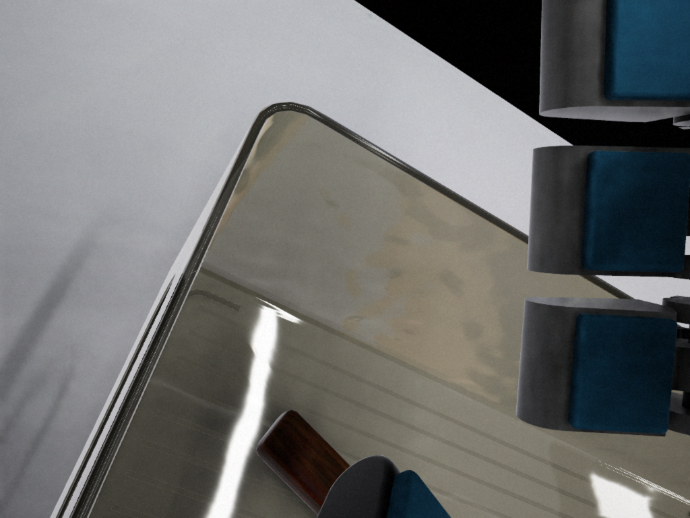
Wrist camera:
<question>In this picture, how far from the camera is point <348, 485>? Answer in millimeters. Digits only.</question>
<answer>108</answer>
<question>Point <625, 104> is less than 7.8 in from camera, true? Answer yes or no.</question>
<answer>Yes</answer>
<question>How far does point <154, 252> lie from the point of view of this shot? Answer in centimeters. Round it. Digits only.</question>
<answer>18</answer>
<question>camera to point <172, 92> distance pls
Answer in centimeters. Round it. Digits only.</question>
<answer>21</answer>
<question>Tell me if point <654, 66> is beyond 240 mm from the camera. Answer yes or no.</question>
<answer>No</answer>
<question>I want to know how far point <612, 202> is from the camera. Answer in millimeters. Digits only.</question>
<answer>108</answer>
